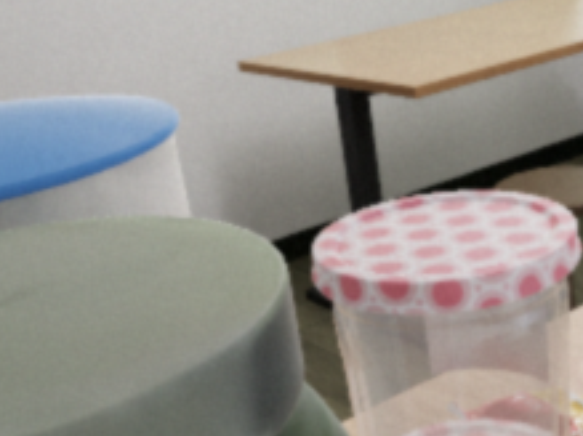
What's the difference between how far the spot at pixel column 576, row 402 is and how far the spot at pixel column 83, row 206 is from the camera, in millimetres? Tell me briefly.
By about 191 mm.

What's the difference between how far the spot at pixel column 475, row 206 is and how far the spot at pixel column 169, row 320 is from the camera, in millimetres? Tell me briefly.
By about 173 mm.

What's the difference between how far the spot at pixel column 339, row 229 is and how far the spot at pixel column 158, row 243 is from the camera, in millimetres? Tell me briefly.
By about 126 mm.

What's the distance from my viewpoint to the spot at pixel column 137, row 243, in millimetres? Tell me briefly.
216 mm, roughly.

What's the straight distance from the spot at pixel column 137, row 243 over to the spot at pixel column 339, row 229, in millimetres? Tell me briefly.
Somewhere around 133 mm.

